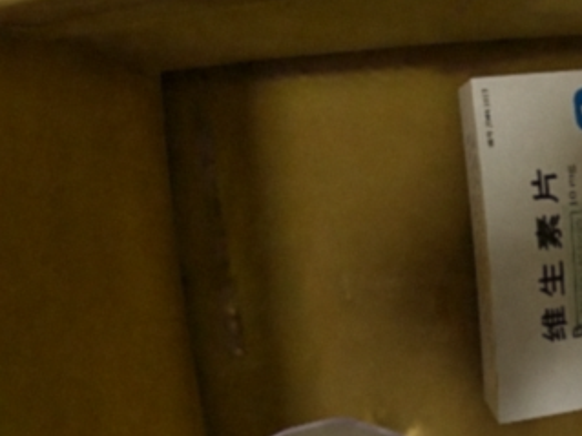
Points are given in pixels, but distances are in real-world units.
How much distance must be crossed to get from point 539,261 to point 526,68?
70mm

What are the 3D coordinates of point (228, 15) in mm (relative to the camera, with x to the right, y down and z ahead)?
(-15, -48, 139)

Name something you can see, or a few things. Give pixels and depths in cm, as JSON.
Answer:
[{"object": "white medicine tablet box", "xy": [548, 186], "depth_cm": 17.8}]

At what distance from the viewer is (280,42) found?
17.9 cm

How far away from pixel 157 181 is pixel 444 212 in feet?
0.323

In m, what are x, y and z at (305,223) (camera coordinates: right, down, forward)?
(0.005, 0.002, 0.211)

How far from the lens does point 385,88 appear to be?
20.5 centimetres

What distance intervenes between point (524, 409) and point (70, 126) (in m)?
0.160

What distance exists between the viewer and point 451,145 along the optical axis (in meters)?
0.204

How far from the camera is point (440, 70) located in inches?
7.99

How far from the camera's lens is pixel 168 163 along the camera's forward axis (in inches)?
8.46

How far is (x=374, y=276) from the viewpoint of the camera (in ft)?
0.689

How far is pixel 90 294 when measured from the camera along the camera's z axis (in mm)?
144

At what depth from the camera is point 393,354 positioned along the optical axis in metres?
0.211
